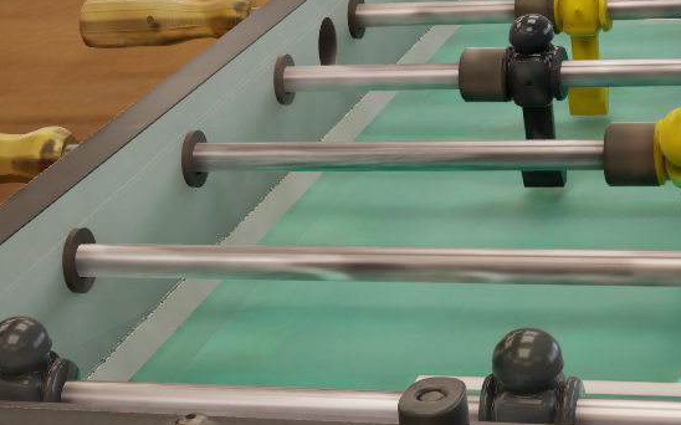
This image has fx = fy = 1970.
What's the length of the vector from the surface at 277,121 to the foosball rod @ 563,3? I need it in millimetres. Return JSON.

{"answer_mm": 213}

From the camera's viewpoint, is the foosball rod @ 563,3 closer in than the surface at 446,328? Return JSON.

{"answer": false}

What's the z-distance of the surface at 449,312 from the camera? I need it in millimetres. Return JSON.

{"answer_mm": 1017}

